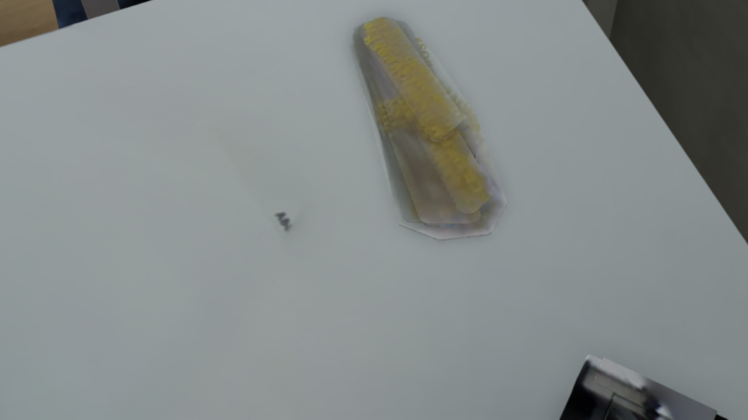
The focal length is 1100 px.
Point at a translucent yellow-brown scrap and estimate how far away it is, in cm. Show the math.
Position in the image: (407, 80)
Edges: (395, 87), (428, 66)
Size in the image = sqrt((428 - 395)^2 + (87 - 66)^2) = 39 px
True size ≈ 2.2 cm
Distance from the camera = focal length * true size / size in the image = 1100 * 2.2 / 39 = 62.1 cm
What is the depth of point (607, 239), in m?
0.534
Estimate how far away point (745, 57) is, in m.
1.102
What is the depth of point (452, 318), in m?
0.516
